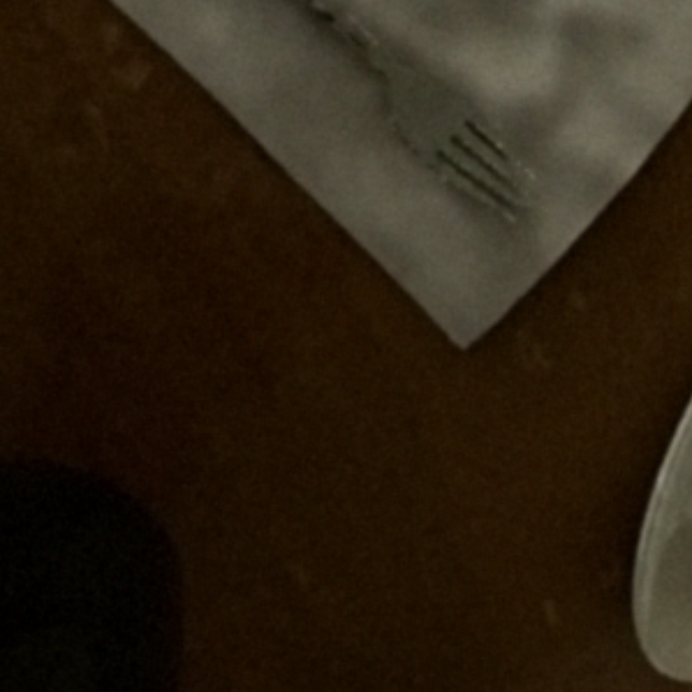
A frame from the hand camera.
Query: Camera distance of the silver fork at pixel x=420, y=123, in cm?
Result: 19.7
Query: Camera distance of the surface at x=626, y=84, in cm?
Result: 20.7
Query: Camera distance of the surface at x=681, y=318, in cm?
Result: 24.3
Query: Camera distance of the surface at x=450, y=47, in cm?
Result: 19.5
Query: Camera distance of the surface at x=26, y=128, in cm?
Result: 17.3
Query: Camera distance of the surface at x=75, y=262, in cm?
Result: 18.7
